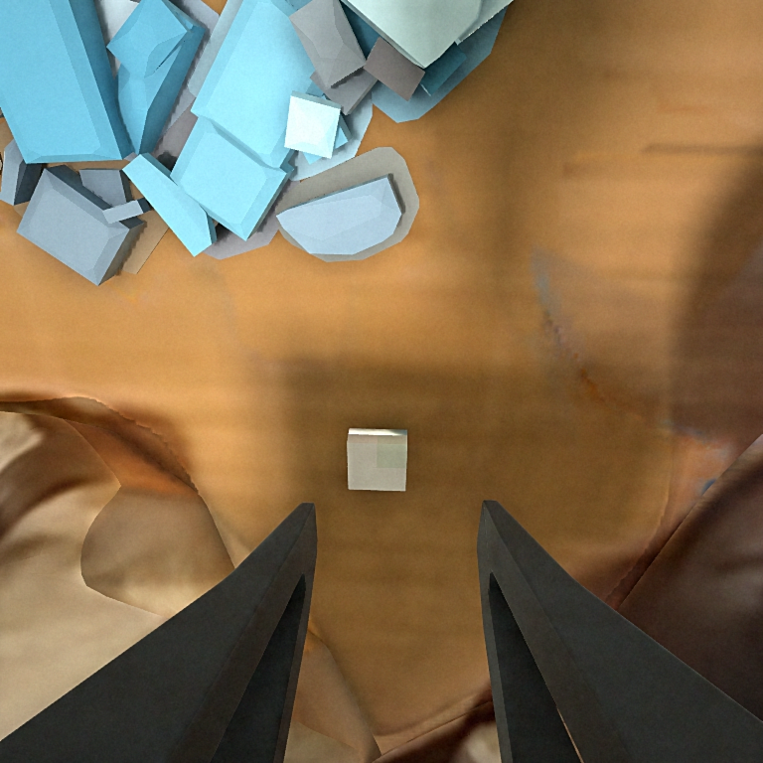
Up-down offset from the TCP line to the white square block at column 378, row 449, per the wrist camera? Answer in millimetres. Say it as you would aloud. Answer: Seven millimetres up
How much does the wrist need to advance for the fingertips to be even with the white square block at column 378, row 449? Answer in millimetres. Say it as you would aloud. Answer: Eighteen millimetres
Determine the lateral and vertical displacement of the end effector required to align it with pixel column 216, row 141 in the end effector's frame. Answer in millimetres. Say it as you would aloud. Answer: Thirty-four millimetres left, seventy-six millimetres up
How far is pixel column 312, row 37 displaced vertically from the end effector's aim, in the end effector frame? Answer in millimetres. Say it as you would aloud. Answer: Ninety-one millimetres up
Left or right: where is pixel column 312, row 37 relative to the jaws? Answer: Left
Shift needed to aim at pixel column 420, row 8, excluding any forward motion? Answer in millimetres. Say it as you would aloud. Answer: Two millimetres right, ninety-four millimetres up
